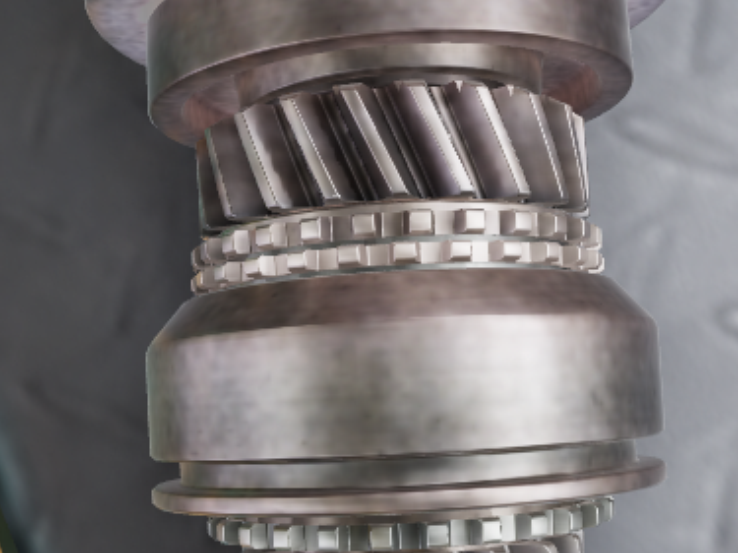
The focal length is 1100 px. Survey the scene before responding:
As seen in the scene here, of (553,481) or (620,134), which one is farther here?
(620,134)

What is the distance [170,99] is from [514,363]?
0.058m

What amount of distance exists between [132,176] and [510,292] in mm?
97

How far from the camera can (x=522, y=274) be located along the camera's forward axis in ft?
0.419

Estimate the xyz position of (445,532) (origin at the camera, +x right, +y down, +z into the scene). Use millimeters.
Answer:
(9, 29, 124)

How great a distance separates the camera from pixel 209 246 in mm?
141

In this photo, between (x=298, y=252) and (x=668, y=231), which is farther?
(x=668, y=231)

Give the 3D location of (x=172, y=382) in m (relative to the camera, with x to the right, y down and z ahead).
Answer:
(-0.024, 0.013, 0.133)

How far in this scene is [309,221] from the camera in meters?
0.129

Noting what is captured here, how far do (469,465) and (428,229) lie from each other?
2.7 cm

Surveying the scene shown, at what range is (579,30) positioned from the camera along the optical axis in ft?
0.434

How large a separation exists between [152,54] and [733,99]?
0.108 m

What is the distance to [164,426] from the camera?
135 millimetres

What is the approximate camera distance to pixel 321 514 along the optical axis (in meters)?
0.119

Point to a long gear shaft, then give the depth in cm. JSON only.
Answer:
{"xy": [475, 372], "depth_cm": 11.9}

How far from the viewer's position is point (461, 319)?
4.72 inches

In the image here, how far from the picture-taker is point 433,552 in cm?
13.2
